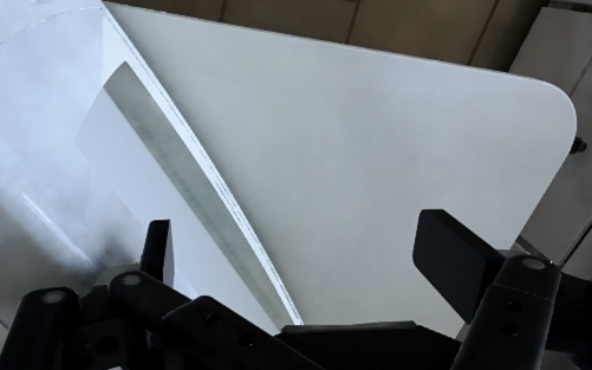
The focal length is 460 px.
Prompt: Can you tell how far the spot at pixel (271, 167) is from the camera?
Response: 46.0 cm

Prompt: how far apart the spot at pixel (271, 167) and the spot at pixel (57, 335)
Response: 37.8 cm

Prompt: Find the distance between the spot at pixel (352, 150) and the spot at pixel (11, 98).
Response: 36.4 cm

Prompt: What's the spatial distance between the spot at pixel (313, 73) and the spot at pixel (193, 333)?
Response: 36.9 cm

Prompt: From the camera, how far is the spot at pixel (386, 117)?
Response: 46.4 cm

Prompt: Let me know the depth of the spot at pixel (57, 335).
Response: 8.6 cm

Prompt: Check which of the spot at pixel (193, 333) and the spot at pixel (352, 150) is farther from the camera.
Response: the spot at pixel (352, 150)

